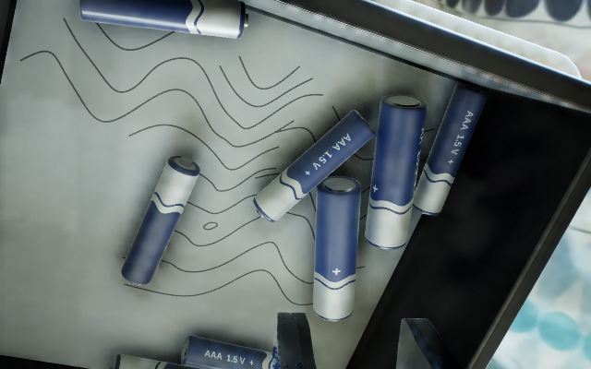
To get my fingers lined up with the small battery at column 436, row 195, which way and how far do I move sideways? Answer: 0.036 m right
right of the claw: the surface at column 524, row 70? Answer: yep
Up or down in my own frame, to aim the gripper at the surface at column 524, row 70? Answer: up
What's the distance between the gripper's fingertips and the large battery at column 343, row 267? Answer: ~0.052 m
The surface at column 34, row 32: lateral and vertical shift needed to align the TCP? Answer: 0.082 m left and 0.079 m up
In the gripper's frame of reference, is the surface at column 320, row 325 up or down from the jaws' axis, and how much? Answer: 0.025 m down
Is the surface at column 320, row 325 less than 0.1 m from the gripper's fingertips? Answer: yep
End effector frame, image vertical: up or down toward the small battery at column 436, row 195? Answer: up
